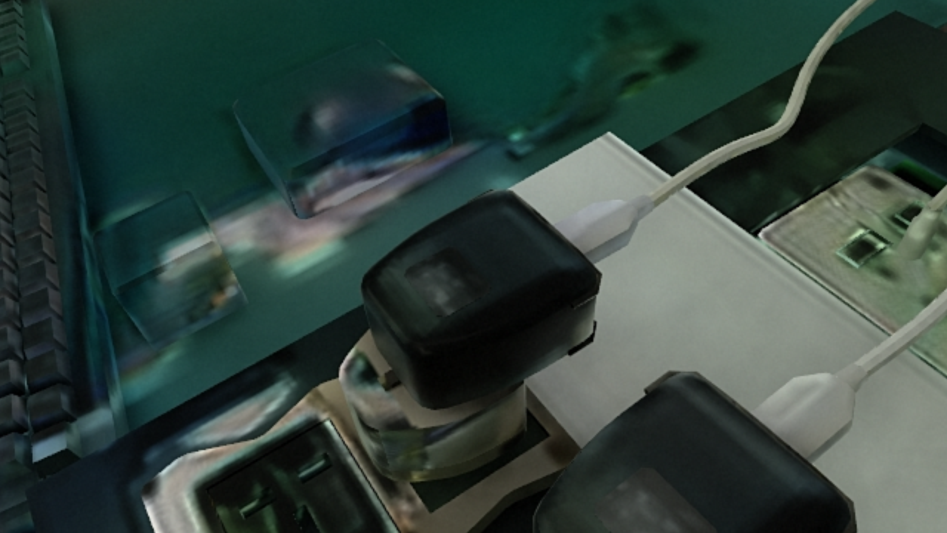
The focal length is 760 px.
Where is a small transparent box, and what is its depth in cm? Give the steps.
Location: (363, 126)
Opposite edges: (260, 164), (427, 81)
Span in pixels = sqrt((427 - 260)^2 + (164 - 81)^2) = 186 px
True span: about 9.4 cm
Distance = focal length * true span / span in pixels = 760 * 9.4 / 186 = 38.4 cm
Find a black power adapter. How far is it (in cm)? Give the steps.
Location: (446, 292)
Opposite edges: (377, 349), (578, 248)
Span in pixels = sqrt((578 - 377)^2 + (349 - 248)^2) = 225 px
True span: about 5.5 cm
Distance = focal length * true span / span in pixels = 760 * 5.5 / 225 = 18.6 cm
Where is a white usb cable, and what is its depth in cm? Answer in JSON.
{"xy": [863, 2], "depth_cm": 26.6}
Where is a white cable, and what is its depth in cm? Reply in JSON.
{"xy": [943, 310], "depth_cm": 17.5}
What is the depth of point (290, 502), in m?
0.208
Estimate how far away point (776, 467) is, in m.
0.143
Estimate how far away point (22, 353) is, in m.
0.326
